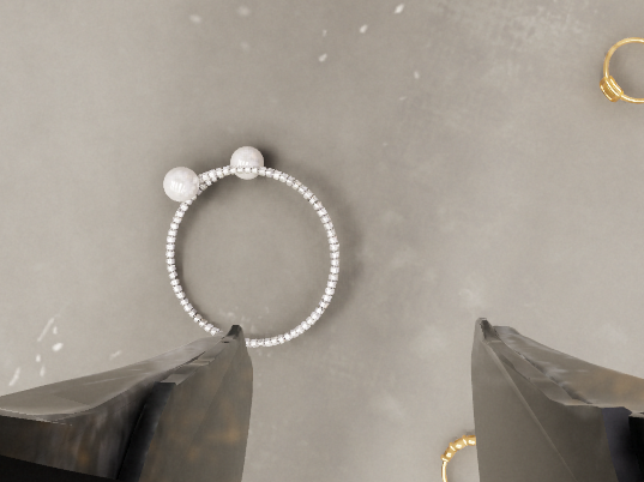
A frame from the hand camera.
In the pointing direction, the distance still to close between the jaws and the silver bracelet at pixel 191,186 is 0.128 m.
The separation between the fingertips and point 513,34 measures 0.181 m.
To reach the silver bracelet at pixel 191,186, the hand has to go left.
